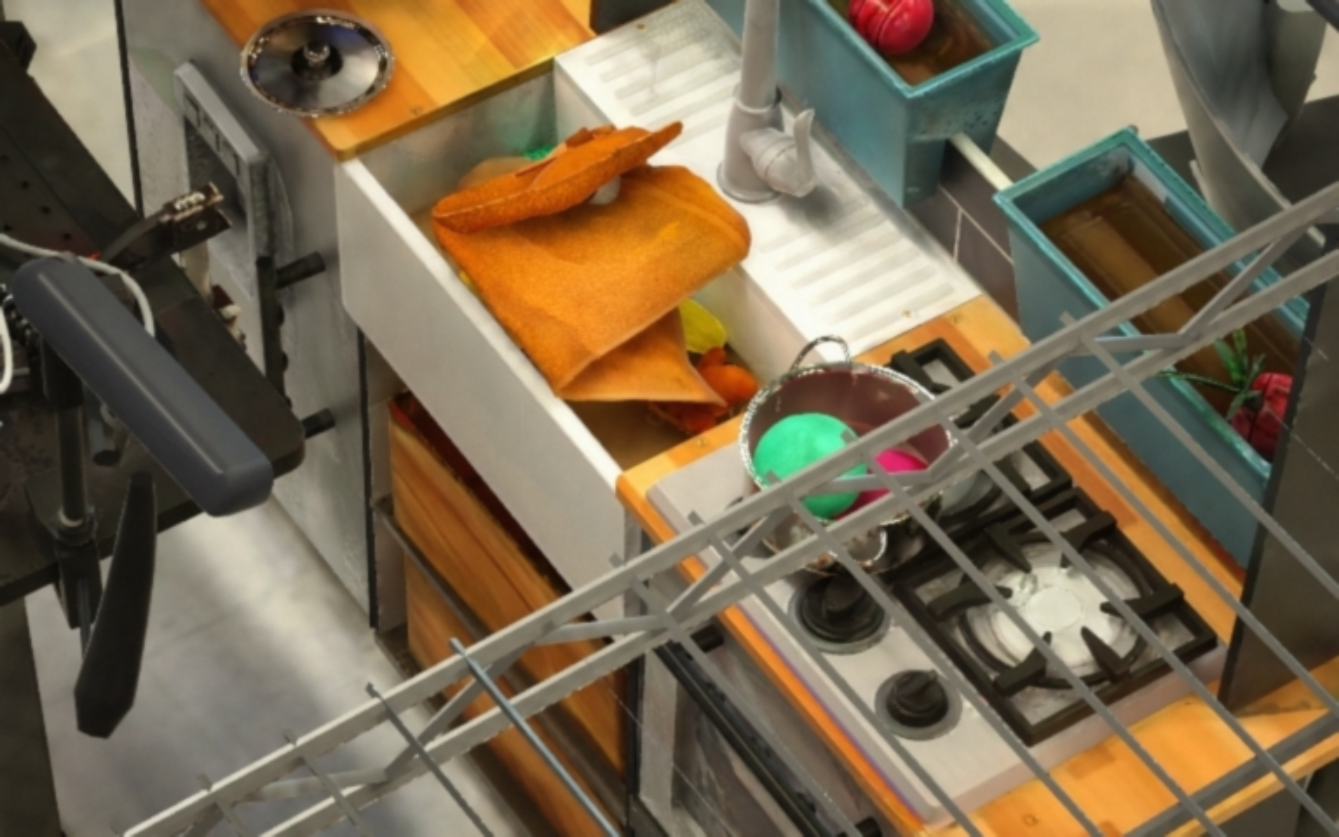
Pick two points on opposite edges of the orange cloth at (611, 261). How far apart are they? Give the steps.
Actual size ≈ 18.6 cm
Endpoints: (542, 158), (705, 402)
Size in pixels = √((705 − 542)² + (402 − 158)²) = 293 px
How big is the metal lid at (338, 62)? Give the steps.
Actual size ≈ 10.0 cm
Endpoints: (240, 62), (393, 62)
Size in pixels = 393 − 240 = 153 px
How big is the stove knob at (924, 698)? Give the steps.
Actual size ≈ 3.6 cm
Endpoints: (886, 702), (948, 697)
Size in pixels = √((948 − 886)² + (702 − 697)²) = 62 px
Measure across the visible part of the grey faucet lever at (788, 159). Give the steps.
Actual size ≈ 4.4 cm
Endpoints: (778, 131), (801, 196)
Size in pixels = √((801 − 778)² + (196 − 131)²) = 69 px
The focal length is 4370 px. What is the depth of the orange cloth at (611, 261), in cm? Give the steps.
Distance from the camera = focal length × actual size ÷ size in pixels = 4370 × 18.6 ÷ 293 = 277.4 cm
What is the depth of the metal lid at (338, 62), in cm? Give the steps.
Distance from the camera = focal length × actual size ÷ size in pixels = 4370 × 10.0 ÷ 153 = 285.6 cm
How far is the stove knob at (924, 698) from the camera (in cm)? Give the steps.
Distance from the camera = focal length × actual size ÷ size in pixels = 4370 × 3.6 ÷ 62 = 253.7 cm
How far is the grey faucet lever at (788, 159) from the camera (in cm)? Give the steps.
Distance from the camera = focal length × actual size ÷ size in pixels = 4370 × 4.4 ÷ 69 = 278.7 cm
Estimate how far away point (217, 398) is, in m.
2.50
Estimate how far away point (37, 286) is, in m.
2.13
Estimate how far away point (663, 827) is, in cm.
286.6
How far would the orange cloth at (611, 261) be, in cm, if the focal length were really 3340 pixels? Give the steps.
Distance from the camera = focal length × actual size ÷ size in pixels = 3340 × 18.6 ÷ 293 = 212.0 cm
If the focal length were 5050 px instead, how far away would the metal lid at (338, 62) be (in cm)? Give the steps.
Distance from the camera = focal length × actual size ÷ size in pixels = 5050 × 10.0 ÷ 153 = 330.1 cm
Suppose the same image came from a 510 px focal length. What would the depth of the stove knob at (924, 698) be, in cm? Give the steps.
Distance from the camera = focal length × actual size ÷ size in pixels = 510 × 3.6 ÷ 62 = 29.6 cm
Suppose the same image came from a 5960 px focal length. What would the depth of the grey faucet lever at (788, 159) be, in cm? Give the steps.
Distance from the camera = focal length × actual size ÷ size in pixels = 5960 × 4.4 ÷ 69 = 380.1 cm
